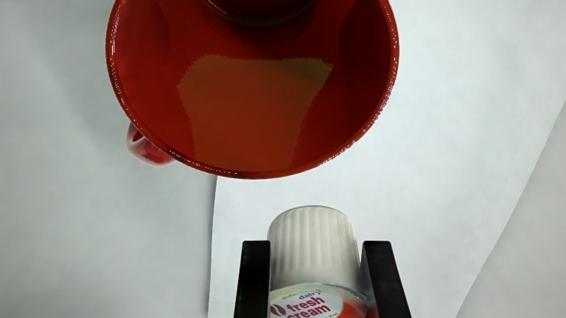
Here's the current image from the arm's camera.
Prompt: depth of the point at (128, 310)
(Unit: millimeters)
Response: 436 millimeters

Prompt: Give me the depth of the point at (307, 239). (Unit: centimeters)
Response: 16 centimeters

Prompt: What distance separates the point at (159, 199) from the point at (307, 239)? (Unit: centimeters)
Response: 23 centimeters

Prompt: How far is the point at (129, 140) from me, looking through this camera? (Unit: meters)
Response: 0.25 meters

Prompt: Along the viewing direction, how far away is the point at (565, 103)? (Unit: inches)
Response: 13 inches

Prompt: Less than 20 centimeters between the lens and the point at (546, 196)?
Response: no

